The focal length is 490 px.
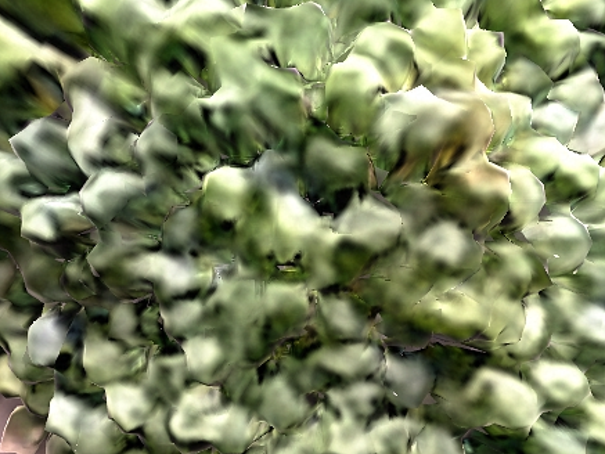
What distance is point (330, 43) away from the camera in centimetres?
10.6

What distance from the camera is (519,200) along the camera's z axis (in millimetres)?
108

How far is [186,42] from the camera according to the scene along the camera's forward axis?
96 mm

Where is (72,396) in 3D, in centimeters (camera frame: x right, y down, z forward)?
(-5.7, 4.2, 11.8)

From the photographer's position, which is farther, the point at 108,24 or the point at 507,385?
the point at 507,385

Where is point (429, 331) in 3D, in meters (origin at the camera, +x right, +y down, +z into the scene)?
(0.028, 0.023, 0.114)

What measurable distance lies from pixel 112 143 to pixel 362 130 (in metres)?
0.051

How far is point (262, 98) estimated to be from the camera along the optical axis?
96mm

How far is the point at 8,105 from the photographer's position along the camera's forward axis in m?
0.096

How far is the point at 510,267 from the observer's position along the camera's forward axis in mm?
112

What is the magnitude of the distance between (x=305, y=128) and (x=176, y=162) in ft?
0.092

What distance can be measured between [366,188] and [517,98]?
0.151 ft

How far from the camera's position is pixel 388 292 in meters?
0.107

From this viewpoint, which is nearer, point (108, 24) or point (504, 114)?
point (108, 24)

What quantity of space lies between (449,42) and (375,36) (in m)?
0.017

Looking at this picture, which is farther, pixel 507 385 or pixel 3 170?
pixel 507 385

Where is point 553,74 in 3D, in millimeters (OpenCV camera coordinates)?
(65, -40, 134)

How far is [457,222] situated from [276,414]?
0.059m

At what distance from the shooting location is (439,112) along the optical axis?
0.094m

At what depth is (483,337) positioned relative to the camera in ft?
0.365
